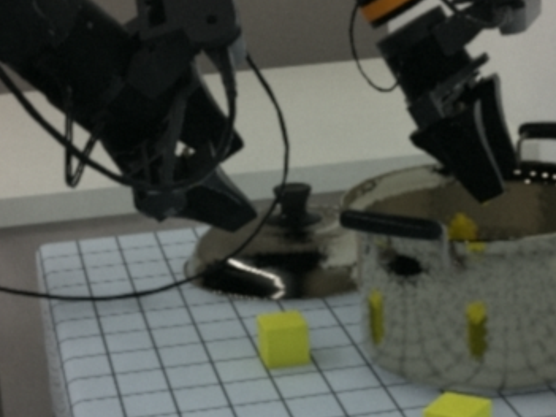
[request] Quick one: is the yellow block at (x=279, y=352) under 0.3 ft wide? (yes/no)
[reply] yes
